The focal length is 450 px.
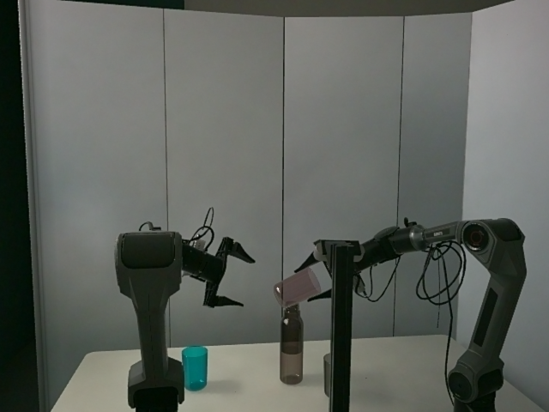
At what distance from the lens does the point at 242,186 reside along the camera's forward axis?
158.2 cm

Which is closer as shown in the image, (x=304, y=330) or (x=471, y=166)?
(x=471, y=166)

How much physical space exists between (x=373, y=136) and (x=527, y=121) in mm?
472

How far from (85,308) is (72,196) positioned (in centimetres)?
38.0

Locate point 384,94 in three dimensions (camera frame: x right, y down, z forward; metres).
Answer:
(0.387, -0.390, 1.570)

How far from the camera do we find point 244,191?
1585 millimetres

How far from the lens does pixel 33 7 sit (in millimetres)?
1366

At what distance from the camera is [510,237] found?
816mm

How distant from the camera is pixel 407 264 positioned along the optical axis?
5.321ft

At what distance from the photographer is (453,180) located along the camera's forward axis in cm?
155.9

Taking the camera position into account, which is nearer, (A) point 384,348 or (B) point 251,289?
(A) point 384,348

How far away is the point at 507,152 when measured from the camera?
4.654 feet

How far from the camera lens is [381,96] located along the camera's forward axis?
5.155 feet

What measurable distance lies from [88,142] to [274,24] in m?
0.743

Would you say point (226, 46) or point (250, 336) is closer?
point (226, 46)

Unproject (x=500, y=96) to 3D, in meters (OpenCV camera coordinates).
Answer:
(0.719, -0.348, 1.428)

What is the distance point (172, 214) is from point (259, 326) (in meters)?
0.523
